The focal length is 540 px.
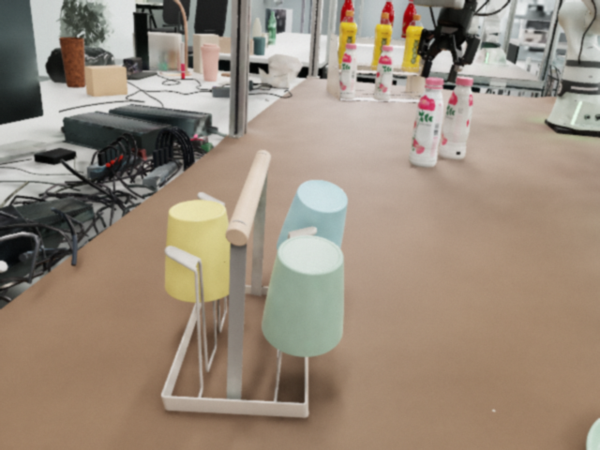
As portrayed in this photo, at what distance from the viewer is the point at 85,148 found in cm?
128.4

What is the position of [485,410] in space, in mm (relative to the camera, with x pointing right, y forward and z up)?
(180, 526, -180)

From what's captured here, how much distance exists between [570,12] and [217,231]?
1628 mm

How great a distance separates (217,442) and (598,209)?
936 millimetres

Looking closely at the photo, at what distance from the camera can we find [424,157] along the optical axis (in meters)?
1.26

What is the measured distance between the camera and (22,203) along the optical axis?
2.978 feet

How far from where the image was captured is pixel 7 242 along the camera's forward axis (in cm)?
72.4

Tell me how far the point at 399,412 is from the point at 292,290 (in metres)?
0.18

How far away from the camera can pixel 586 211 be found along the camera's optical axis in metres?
1.07

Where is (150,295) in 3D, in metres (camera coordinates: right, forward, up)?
(-0.188, 0.682, -0.089)

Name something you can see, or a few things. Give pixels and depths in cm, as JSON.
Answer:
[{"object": "cup rack", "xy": [246, 205], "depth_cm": 45.6}, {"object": "pale grey slab", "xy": [18, 148], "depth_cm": 122.5}, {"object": "green cup", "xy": [294, 314], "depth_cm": 44.6}, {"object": "white bottle", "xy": [460, 93], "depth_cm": 130.2}]

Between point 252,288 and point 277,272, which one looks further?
point 252,288

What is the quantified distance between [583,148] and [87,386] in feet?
4.95

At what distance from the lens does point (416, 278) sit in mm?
767

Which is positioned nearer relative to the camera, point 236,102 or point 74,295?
point 74,295

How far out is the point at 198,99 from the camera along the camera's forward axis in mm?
1925

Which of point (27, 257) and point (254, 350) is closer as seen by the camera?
point (254, 350)

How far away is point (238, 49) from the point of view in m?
1.35
